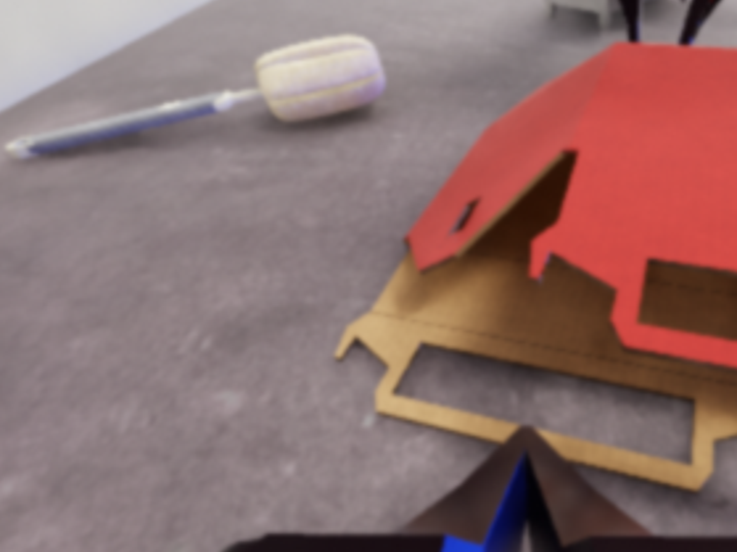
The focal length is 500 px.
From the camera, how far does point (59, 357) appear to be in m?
0.282

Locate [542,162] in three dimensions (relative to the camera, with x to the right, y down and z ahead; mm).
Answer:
(81, -50, 209)

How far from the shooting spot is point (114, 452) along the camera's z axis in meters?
0.228

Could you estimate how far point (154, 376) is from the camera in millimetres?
257

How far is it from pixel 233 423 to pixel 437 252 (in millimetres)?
109

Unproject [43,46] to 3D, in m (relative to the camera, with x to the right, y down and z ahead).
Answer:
(-0.298, -0.229, 0.642)

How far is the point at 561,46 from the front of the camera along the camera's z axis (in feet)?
1.699

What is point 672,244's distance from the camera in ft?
0.459

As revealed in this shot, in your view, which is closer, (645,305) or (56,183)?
(645,305)

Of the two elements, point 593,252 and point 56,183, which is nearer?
point 593,252

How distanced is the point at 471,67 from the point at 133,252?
35.0 centimetres

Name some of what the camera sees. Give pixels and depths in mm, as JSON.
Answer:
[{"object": "box", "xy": [648, 183], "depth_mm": 167}, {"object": "brush", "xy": [318, 91], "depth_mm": 430}]

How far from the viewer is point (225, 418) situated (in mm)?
226

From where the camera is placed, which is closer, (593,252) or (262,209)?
(593,252)

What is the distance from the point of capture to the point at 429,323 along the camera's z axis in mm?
234

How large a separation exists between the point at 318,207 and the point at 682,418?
0.252 m

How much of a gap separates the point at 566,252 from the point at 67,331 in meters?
0.251

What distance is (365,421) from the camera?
0.675ft
